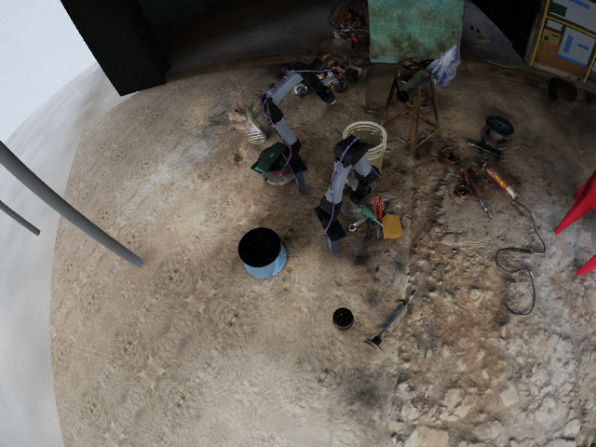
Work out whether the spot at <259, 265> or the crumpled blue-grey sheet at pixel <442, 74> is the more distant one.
crumpled blue-grey sheet at pixel <442, 74>
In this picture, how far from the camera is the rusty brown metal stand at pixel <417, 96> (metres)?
1.48
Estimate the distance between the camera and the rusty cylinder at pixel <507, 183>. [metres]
1.47
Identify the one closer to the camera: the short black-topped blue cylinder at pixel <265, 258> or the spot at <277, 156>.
short black-topped blue cylinder at pixel <265, 258>
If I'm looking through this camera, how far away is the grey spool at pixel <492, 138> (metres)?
1.75
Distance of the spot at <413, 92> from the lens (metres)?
1.52
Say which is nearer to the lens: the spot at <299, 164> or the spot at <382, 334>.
spot at <382, 334>
